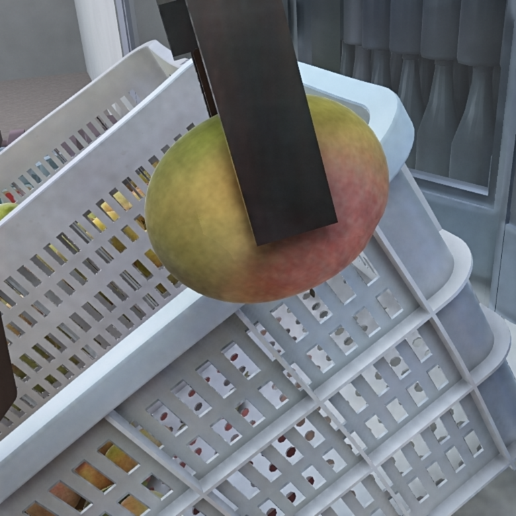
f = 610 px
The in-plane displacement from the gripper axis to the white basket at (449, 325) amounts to 11cm to the right and 12cm down.
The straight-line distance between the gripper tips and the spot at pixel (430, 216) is 31cm.
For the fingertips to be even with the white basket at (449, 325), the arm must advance 26cm.
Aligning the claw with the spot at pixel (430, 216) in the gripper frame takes 11cm to the right and 6cm down.
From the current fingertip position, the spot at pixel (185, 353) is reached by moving 4cm to the left, 11cm down and 21cm forward.
